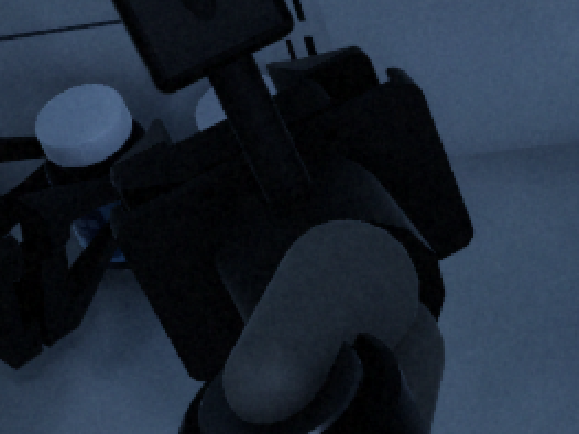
- From where this photo was taken, how far away is the spot at x=357, y=82 in cm? Roughly is fine.
- It's about 47 cm away.
- Please determine how far apart the spot at x=445, y=426 and the spot at x=161, y=263 are. Give it in cm. Roughly is fine.
- About 22 cm.
- What's the as-the-crow-flies distance from the spot at x=100, y=135 to the spot at x=313, y=406 in cm? Roughly is fine.
- Estimated: 34 cm.
- Estimate how far the spot at x=439, y=338 lies from the spot at x=357, y=82 in the physical scene. Give it in cm. Roughly is fine.
- Roughly 10 cm in a straight line.
- Camera-wise, the spot at x=161, y=263 or the spot at x=445, y=426, which is closer?
- The spot at x=161, y=263 sits closer.
- Find the distance between the spot at x=100, y=135 and the camera. Give it in cm. Roughly is fine.
- Somewhere near 66 cm.
